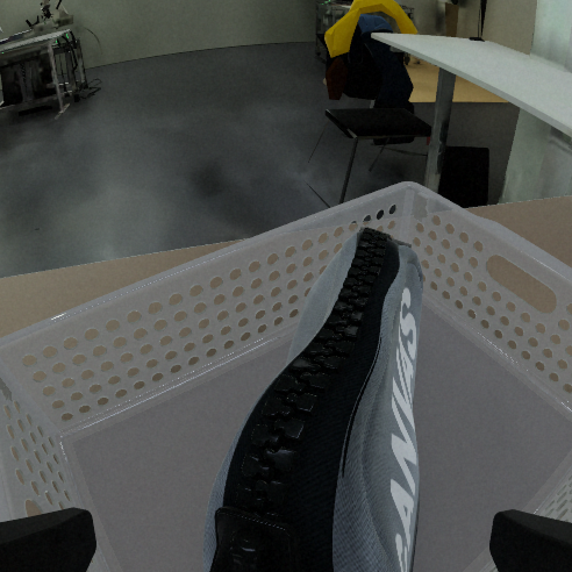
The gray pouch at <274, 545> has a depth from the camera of 3.8 inches.
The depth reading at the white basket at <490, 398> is 9.1 inches.
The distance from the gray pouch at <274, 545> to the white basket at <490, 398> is 7.2 inches.
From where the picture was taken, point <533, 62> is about 47.1 inches away.
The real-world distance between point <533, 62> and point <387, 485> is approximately 63.2 inches.
